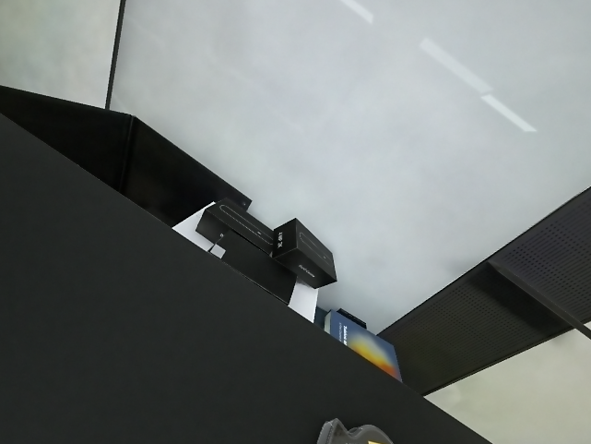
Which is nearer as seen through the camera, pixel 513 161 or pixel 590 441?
pixel 513 161

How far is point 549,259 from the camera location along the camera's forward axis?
1.819 ft

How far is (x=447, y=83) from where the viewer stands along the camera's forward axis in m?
0.481

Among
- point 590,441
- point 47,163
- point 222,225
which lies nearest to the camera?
point 47,163

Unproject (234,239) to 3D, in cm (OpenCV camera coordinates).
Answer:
(-14.2, 4.2, 51.2)

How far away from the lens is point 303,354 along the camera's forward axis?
23.8 centimetres

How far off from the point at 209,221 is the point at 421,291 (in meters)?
0.653

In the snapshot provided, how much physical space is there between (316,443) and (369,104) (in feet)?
1.984

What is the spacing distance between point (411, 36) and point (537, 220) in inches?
20.37

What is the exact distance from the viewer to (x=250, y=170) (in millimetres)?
674

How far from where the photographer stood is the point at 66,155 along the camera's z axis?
0.629 meters

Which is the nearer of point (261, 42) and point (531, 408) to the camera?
point (261, 42)

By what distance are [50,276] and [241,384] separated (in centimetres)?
17.3

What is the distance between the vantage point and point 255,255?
512 millimetres

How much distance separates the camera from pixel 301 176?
641 millimetres

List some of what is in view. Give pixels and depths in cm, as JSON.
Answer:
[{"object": "black box", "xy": [242, 226], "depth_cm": 56.4}]

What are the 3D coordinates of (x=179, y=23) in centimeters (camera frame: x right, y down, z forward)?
(-30.0, -51.0, 57.4)

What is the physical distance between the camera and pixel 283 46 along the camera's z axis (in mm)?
534
